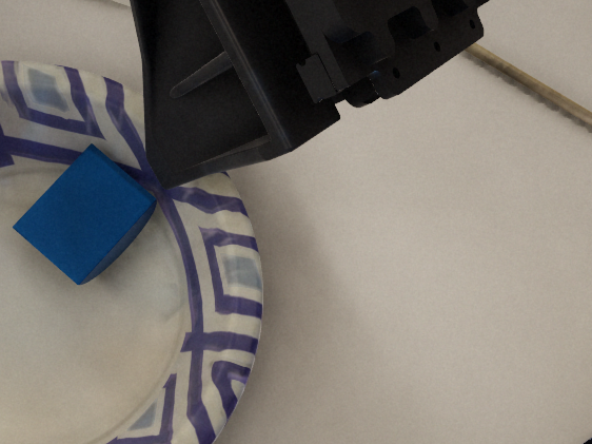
estimated depth of the small blue block at (x=73, y=216) (cm): 24.4
estimated depth of the thin wooden stick at (x=502, y=69) (cm): 30.4
estimated depth of pixel (x=7, y=239) (cm): 25.5
estimated depth of pixel (x=32, y=399) (cm): 24.2
estimated depth of pixel (x=110, y=354) (cm): 24.9
estimated depth of pixel (x=216, y=71) (cm): 16.5
dist the thin wooden stick at (x=502, y=69) to the small blue block at (x=73, y=216) (cm): 18.3
camera range to pixel (x=47, y=291) (cm): 25.2
